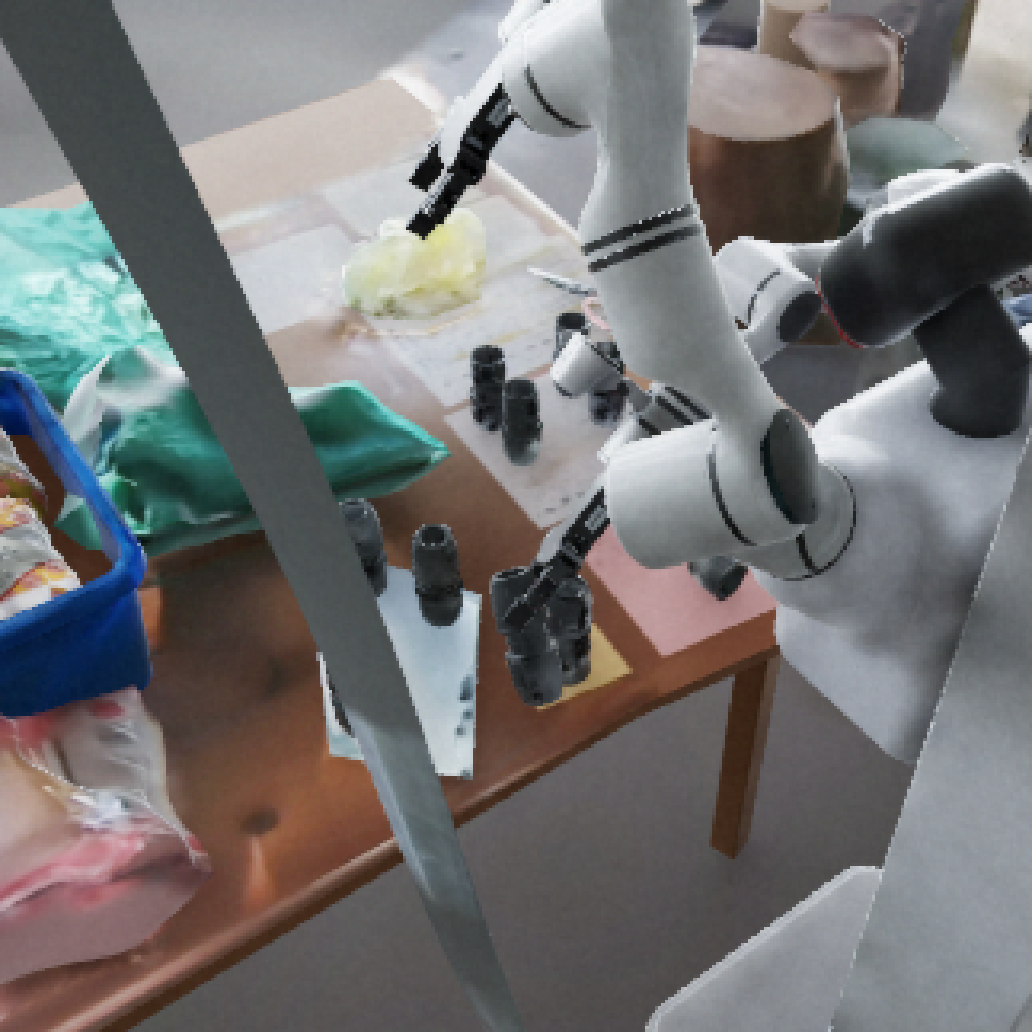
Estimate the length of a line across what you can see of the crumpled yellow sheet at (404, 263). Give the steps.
Physical size ~ 17.3 cm
Opposite edges: (345, 263), (484, 263)
Size in pixels = 484 - 345 = 139 px
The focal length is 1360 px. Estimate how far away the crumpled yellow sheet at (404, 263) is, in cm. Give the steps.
Depth = focal length * physical size / size in pixels = 1360 * 17.3 / 139 = 169.3 cm
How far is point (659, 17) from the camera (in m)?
0.714
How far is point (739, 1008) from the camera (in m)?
1.597
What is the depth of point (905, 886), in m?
1.094
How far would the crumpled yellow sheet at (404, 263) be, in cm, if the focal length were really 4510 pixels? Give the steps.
Depth = focal length * physical size / size in pixels = 4510 * 17.3 / 139 = 561.3 cm
